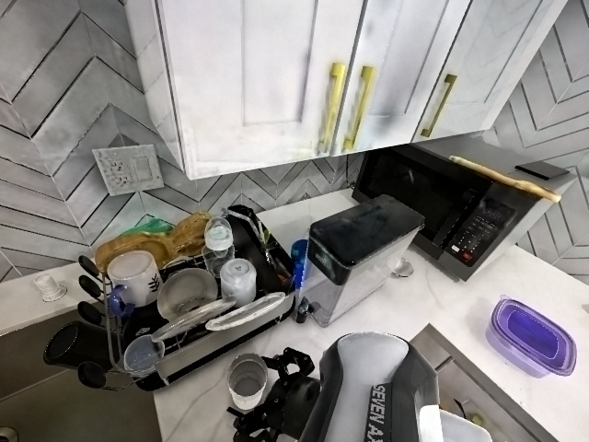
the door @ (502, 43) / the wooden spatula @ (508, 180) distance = 39 centimetres
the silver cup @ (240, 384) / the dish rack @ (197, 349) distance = 12 centimetres
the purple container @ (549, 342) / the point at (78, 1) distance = 122 centimetres
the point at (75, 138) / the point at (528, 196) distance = 105 centimetres
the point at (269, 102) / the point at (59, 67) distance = 42 centimetres
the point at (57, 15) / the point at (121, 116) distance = 18 centimetres
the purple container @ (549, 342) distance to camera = 58 centimetres
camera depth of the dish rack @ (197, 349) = 43 centimetres
